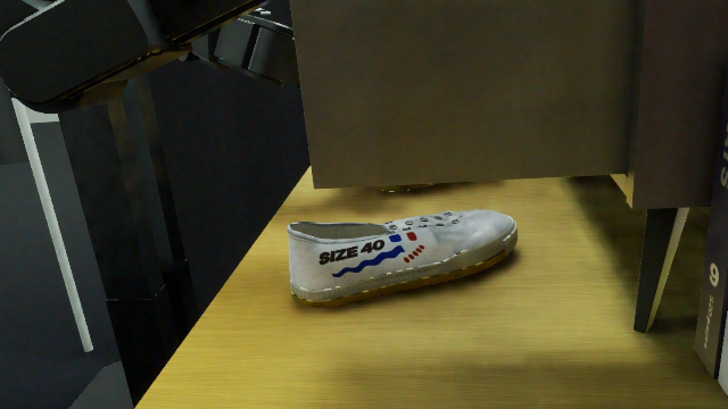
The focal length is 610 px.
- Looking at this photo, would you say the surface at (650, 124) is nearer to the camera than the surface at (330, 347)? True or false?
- True.
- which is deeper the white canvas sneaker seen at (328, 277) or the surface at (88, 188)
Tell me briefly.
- I think the surface at (88, 188).
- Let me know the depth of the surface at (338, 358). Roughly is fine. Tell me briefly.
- The surface at (338, 358) sits about 51 centimetres away.
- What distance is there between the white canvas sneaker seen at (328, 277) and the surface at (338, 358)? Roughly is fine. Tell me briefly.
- approx 9 centimetres
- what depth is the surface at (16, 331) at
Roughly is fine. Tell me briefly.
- 211 centimetres, roughly.
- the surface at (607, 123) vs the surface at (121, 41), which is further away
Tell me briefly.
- The farther one is the surface at (121, 41).
